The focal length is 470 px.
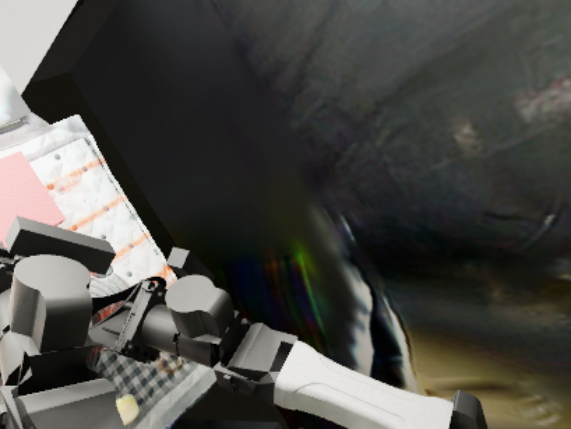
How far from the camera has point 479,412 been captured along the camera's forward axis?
0.494m

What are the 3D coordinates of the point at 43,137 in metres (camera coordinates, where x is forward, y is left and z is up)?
(0.687, 0.363, 0.113)

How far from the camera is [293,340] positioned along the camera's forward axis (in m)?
0.542

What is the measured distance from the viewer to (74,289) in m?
0.349

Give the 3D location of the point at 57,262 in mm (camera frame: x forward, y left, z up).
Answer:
(376, 190, -40)

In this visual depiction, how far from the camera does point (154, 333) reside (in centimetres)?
57.4

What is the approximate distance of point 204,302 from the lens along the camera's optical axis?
1.668 ft

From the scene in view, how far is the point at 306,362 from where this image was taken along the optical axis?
52.1 cm

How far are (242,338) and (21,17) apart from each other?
20.50 inches

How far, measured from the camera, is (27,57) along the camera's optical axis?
0.746 m

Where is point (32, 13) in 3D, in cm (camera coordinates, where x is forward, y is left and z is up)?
(63.8, 34.6, 27.2)

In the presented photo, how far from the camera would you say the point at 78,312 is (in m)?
0.341

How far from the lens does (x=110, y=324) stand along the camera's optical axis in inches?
24.19
